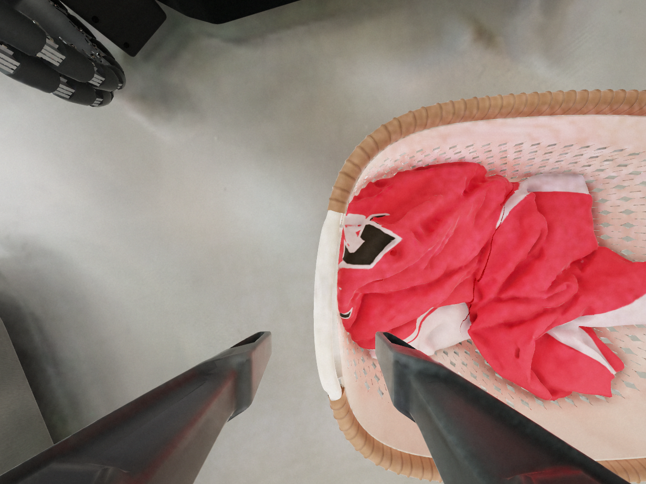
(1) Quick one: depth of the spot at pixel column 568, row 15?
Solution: 250 millimeters.
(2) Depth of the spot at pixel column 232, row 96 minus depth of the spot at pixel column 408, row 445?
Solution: 110 millimeters.
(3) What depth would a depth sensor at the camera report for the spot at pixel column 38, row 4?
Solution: 198 millimeters.
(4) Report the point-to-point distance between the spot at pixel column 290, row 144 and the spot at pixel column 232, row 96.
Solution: 84 millimeters.
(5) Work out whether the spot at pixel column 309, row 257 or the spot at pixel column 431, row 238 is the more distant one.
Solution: The spot at pixel column 309, row 257.
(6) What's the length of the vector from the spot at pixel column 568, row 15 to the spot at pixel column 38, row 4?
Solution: 513 millimeters.
